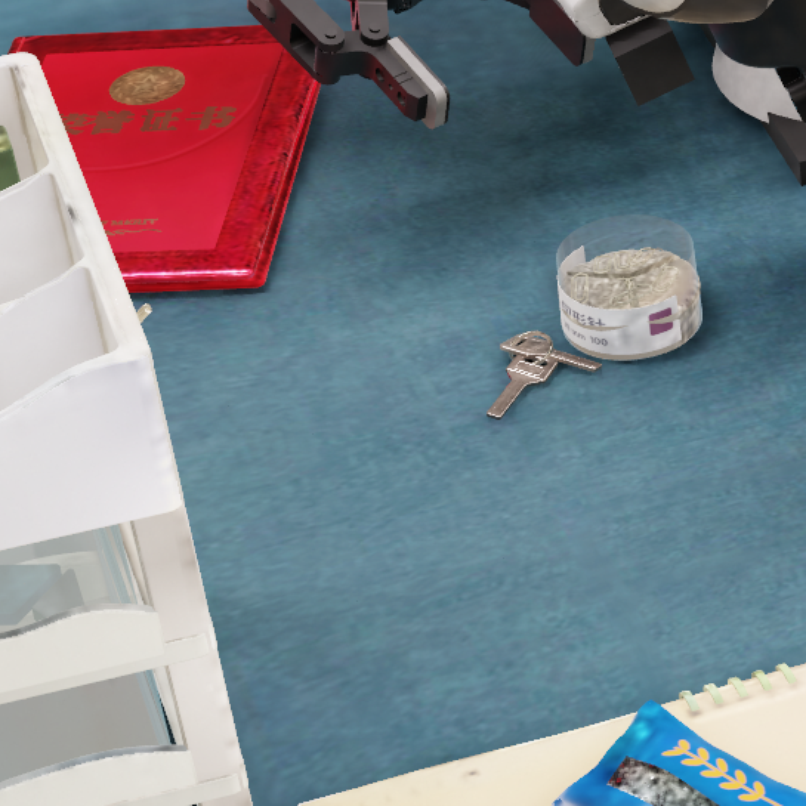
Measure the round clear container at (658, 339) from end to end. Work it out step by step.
True span ~ 5.8 cm
Endpoints: (559, 296), (697, 278)
Span in the image = sqrt((697 - 559)**2 + (296 - 278)**2) = 139 px
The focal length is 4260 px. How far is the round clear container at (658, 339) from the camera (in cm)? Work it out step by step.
Distance from the camera = focal length * true span / span in the image = 4260 * 5.8 / 139 = 177.8 cm
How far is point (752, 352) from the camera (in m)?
1.765
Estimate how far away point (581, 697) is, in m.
1.583
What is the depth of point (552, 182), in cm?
189.2
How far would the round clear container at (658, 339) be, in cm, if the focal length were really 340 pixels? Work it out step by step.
Distance from the camera = focal length * true span / span in the image = 340 * 5.8 / 139 = 14.2 cm
